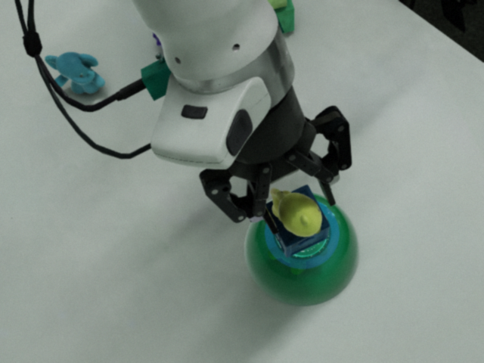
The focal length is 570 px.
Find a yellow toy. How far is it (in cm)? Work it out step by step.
Position in the image: (294, 213)
Opposite edges: (290, 232), (299, 192)
Span in pixels = √((299 - 290)² + (232 - 192)²) = 41 px
Actual span ≈ 4.0 cm
Distance from the camera = focal length · actual span / span in pixels = 570 · 4.0 / 41 = 55.6 cm
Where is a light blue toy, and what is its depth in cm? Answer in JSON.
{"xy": [76, 67], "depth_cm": 79.6}
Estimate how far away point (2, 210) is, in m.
0.81
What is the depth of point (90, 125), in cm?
85.2
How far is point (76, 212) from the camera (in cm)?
80.4
